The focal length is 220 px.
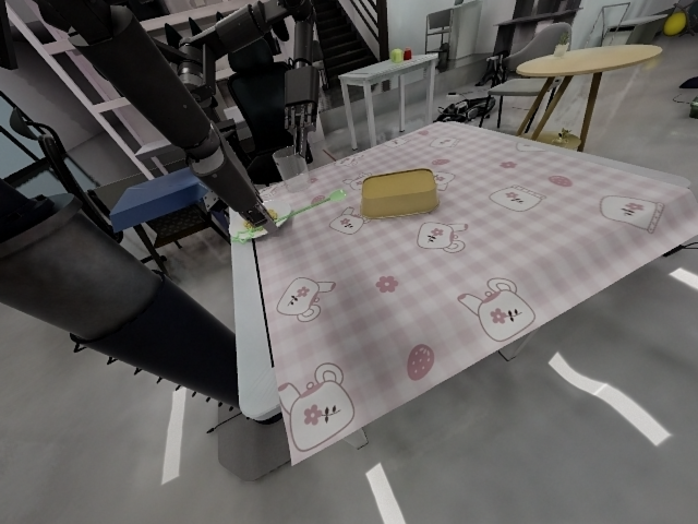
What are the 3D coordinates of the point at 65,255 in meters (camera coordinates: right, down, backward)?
(-0.429, -0.009, -0.339)

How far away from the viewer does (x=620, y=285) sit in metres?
1.070

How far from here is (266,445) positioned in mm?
872

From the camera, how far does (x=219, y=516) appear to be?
781mm

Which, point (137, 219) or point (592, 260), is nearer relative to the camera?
point (592, 260)

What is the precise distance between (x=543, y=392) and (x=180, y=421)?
1534mm

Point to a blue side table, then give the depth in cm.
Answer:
[147, 209], 135.9 cm

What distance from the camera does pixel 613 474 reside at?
0.683 meters

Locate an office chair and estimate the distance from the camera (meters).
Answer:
[45,140], 1.105 meters

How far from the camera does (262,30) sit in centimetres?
56.0

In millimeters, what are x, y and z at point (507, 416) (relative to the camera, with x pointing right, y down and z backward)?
(582, 566, -821)

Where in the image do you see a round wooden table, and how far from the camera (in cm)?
(541, 69), 129.1 cm

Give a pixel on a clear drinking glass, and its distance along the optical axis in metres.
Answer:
(285, 162), 0.573 metres

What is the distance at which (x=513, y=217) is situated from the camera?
15.98 inches

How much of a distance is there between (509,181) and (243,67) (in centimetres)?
208.5

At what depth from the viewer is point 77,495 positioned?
35.52 inches

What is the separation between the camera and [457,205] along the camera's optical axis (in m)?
0.460

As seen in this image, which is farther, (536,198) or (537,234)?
(536,198)

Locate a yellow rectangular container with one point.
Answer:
(390, 197)

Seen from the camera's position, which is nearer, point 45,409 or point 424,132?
point 424,132

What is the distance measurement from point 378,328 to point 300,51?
0.671 metres

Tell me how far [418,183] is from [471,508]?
97.5 cm
